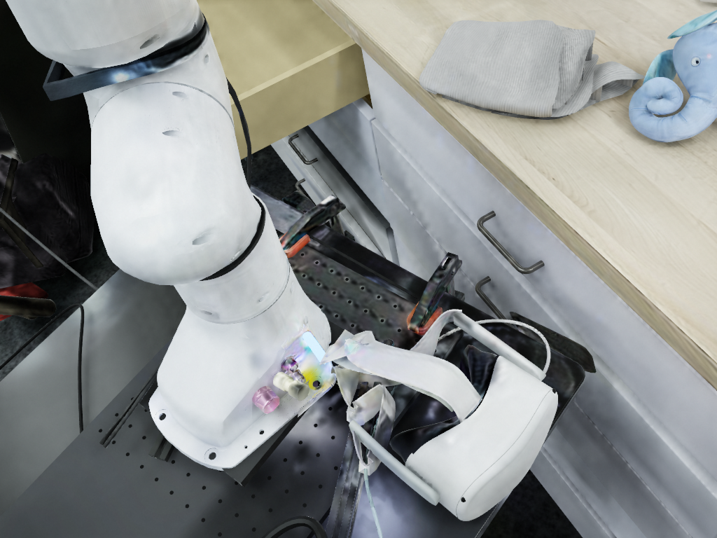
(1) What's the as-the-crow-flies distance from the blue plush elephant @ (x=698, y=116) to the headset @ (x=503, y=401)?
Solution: I'd say 37.9 centimetres.
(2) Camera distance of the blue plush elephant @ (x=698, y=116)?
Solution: 78.2 centimetres from the camera.
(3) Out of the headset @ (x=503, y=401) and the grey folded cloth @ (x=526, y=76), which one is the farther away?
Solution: The grey folded cloth lies farther out.
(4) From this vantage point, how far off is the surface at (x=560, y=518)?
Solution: Looks like 143.3 centimetres.
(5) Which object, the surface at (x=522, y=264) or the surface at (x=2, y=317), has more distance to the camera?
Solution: Farther: the surface at (x=2, y=317)
